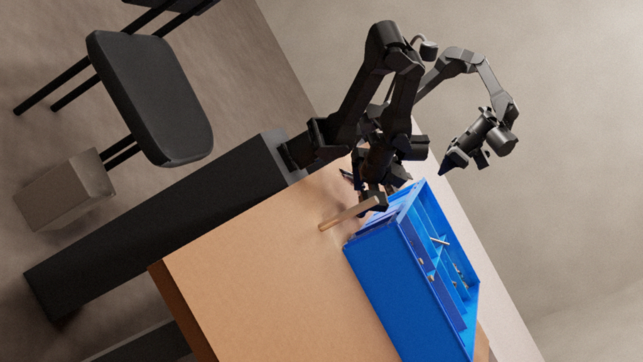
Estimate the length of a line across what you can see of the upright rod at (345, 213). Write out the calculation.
Physical size ≈ 14.3 cm
Edges: (318, 228), (377, 198)
Size in the image = √((377 - 318)² + (228 - 198)²) = 66 px
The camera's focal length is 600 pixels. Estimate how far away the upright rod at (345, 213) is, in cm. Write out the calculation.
Depth = focal length × physical size / size in the image = 600 × 14.3 / 66 = 130.0 cm
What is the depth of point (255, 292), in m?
0.931
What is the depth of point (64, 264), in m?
1.442
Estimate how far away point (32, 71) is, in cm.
186.0
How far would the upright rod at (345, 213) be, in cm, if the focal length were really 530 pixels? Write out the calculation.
Depth = focal length × physical size / size in the image = 530 × 14.3 / 66 = 114.8 cm
